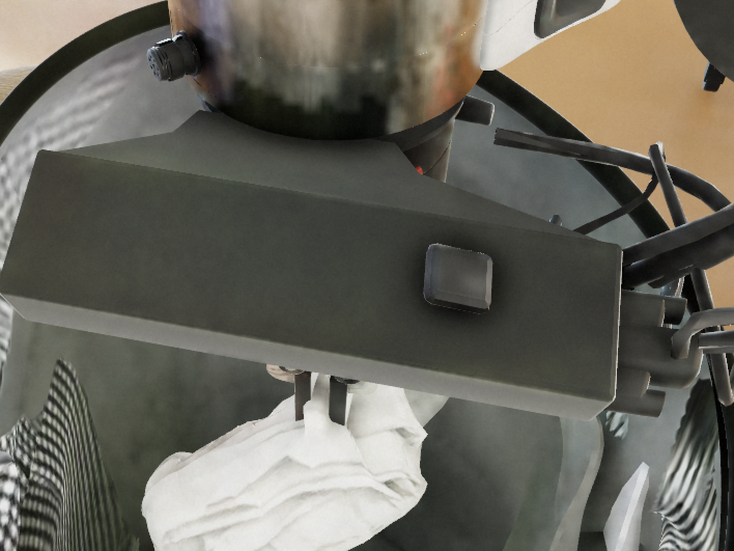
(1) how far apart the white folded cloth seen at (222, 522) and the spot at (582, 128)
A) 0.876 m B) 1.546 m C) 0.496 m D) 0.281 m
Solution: B
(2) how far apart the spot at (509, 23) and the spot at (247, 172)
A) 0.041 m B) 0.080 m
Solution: B
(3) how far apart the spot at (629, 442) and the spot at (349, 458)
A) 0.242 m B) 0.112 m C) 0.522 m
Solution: B
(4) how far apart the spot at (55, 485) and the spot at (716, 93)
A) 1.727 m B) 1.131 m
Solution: A
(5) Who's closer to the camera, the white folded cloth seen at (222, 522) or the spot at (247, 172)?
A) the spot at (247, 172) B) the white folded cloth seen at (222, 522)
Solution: A
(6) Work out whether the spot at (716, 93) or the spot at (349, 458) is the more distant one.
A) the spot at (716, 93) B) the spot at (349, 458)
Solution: A
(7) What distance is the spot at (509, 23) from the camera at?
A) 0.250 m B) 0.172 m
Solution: A
